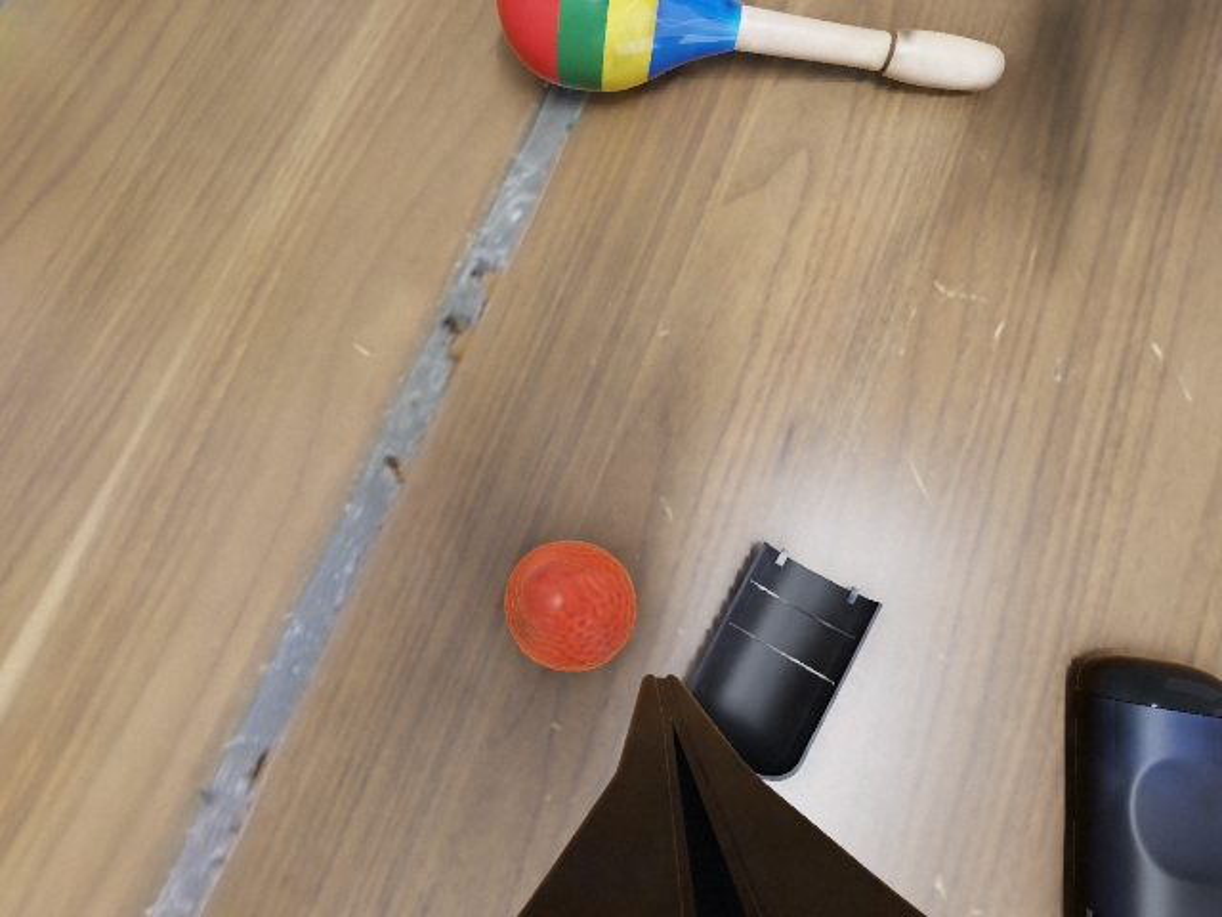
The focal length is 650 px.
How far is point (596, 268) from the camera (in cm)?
25.4
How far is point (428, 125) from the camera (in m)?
0.273
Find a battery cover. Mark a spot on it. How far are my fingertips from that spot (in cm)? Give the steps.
Where the fingertips would meet: pixel (657, 690), depth ≈ 11.4 cm
Battery cover: pixel (770, 652), depth ≈ 22.0 cm
Forward = object depth - fingertip depth = 22.0 - 11.4 = 10.6 cm
Right of the fingertips ≈ 4.6 cm
Down from the fingertips ≈ 2.5 cm
Total distance = √(forward² + right² + down²) = √(10.6² + 4.6² + 2.5²) = 11.8 cm
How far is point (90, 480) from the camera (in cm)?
25.3
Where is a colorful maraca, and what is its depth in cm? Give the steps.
Position in the image: (577, 60)
Opposite edges: (511, 45), (996, 45)
Size in the image = 996 - 511 = 485 px
Actual size ≈ 17.9 cm
Distance = focal length · actual size / size in the image = 650 · 17.9 / 485 = 24.0 cm
